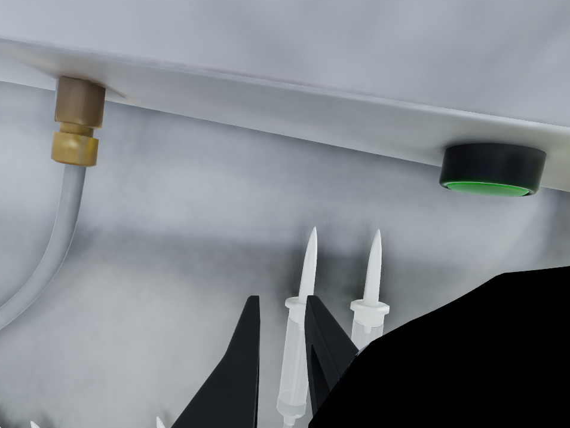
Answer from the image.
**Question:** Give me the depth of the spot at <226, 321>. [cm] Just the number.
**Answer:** 17.2

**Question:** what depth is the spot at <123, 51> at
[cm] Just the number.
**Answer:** 8.7

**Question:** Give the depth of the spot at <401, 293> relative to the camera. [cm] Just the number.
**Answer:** 17.6

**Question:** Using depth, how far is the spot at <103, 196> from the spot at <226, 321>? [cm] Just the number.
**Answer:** 7.3

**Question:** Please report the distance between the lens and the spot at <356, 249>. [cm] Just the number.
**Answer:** 17.3

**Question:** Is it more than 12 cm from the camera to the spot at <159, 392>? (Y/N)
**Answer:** Y

